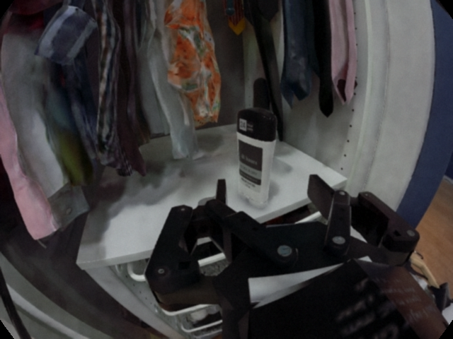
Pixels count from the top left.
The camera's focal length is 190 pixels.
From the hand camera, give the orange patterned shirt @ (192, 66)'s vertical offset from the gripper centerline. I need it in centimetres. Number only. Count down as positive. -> -13.4
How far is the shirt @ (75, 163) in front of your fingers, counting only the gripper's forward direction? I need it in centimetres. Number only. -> 2.6
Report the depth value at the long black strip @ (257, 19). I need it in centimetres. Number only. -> 34.2
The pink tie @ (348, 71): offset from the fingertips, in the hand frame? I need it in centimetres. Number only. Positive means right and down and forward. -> (14.2, -13.3, 9.4)
